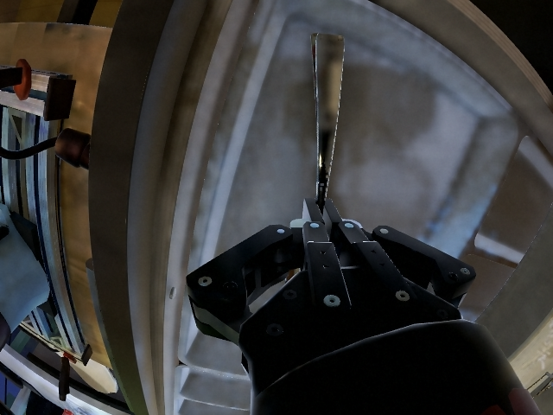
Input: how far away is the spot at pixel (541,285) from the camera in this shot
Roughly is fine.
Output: Around 0.07 m.
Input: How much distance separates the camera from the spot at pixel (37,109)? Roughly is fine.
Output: Around 0.14 m.
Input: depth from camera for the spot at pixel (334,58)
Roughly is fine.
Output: Around 0.13 m.
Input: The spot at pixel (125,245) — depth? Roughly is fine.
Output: Around 0.08 m.
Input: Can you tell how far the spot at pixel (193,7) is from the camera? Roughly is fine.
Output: Around 0.06 m.
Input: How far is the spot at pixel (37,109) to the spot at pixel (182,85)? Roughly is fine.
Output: Around 0.18 m.
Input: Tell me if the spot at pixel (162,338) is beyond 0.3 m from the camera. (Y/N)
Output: N.
